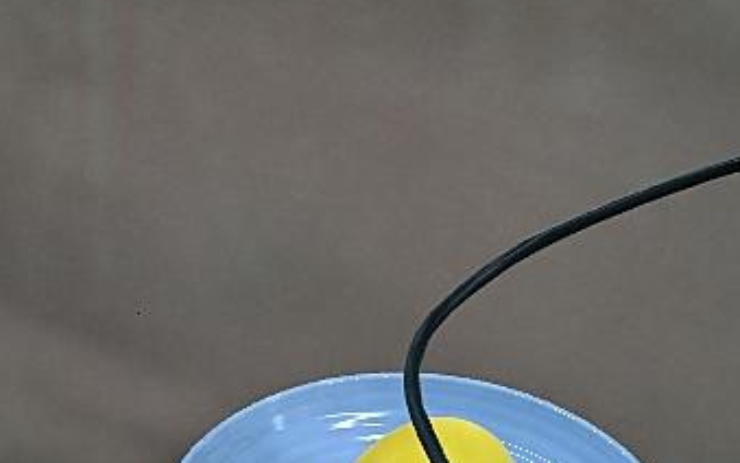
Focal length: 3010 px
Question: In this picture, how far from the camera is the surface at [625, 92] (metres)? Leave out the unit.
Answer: 1.43

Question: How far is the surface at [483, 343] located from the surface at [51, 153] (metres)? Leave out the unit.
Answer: 0.23

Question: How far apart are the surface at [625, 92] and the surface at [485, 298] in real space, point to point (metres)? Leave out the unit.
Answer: 0.18

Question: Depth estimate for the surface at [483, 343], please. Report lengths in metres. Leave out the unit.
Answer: 1.27

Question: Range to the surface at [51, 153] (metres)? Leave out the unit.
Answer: 1.36

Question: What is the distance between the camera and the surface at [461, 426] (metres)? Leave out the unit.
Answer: 1.12

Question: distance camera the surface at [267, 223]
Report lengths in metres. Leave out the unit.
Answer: 1.33

